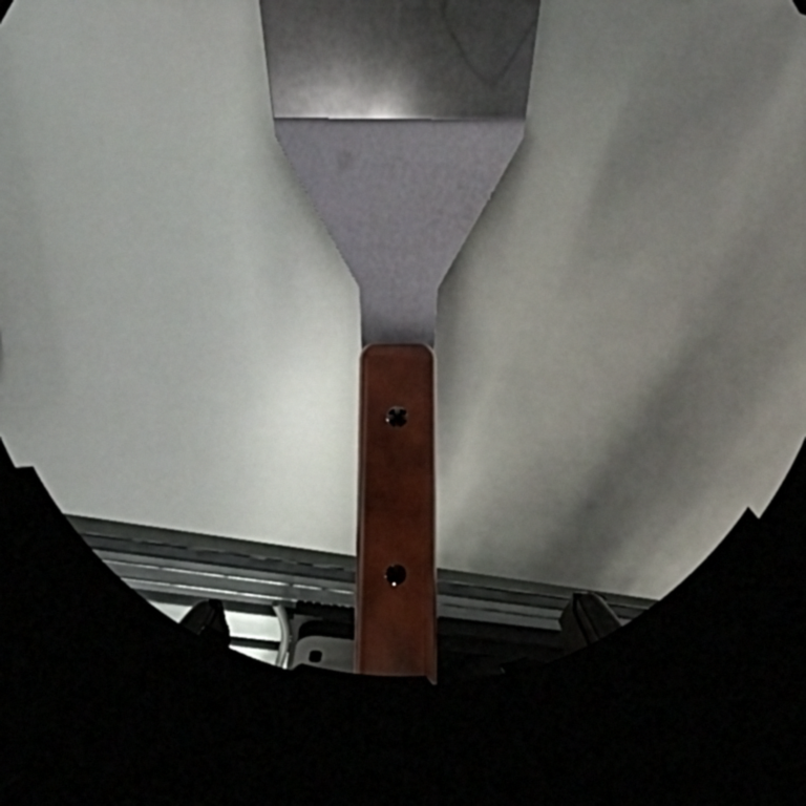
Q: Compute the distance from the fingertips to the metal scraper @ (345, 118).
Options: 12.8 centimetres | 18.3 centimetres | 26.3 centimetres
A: 12.8 centimetres
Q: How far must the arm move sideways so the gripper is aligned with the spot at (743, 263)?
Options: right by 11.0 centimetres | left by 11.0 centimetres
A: right by 11.0 centimetres
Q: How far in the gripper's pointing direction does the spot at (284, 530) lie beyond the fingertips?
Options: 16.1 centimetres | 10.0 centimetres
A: 10.0 centimetres
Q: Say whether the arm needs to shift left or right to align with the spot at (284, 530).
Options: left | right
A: left
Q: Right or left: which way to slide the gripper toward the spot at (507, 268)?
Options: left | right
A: right
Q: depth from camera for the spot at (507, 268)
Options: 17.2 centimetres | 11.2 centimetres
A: 17.2 centimetres
